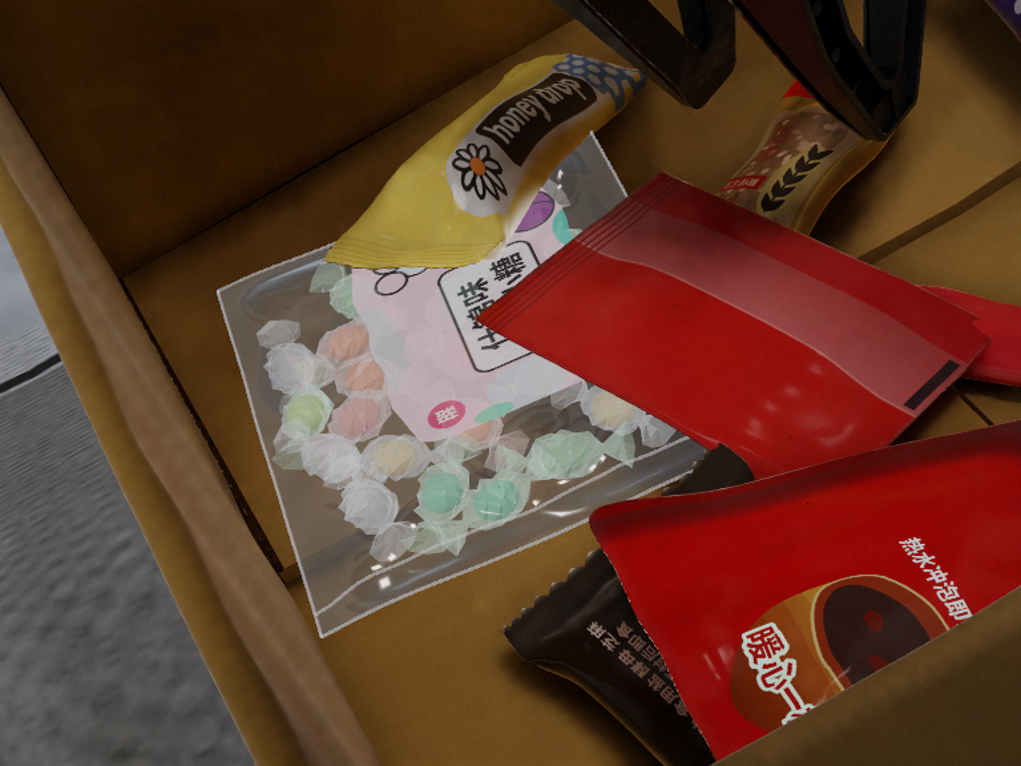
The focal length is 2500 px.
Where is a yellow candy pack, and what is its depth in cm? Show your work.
Pixel: (463, 198)
Edge pixels: (440, 130), (528, 207)
Size in the image = √((528 - 440)² + (207 - 130)²) = 117 px
Real size ≈ 2.4 cm
Distance from the camera = focal length · real size / size in the image = 2500 · 2.4 / 117 = 51.3 cm
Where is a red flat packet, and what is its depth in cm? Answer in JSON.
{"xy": [745, 318], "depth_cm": 46.4}
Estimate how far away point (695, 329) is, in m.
0.47
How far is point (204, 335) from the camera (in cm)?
55.3
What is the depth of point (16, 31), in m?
0.55
